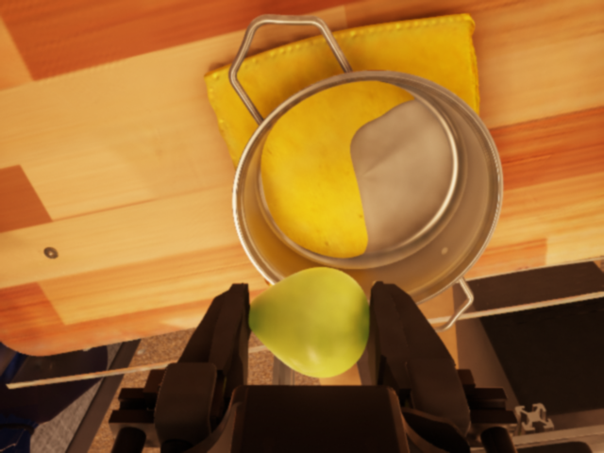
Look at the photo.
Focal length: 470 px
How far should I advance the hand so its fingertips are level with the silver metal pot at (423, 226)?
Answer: 6.1 cm.
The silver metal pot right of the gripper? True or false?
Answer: True.
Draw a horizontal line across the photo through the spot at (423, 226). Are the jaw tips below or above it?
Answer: Below.
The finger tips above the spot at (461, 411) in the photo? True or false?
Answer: True.
